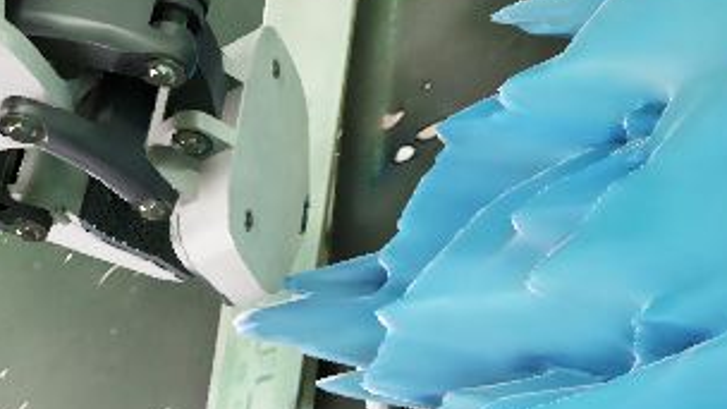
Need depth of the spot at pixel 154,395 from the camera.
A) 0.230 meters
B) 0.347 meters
B
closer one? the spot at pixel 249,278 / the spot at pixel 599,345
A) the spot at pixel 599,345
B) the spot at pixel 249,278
A
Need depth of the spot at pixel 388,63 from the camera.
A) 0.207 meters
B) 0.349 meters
B
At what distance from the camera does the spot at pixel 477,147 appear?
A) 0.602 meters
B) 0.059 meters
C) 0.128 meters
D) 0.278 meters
D
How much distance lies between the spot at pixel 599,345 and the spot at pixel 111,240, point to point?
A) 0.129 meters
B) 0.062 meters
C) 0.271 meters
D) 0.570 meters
A
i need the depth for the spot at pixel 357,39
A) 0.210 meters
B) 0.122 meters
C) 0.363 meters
C
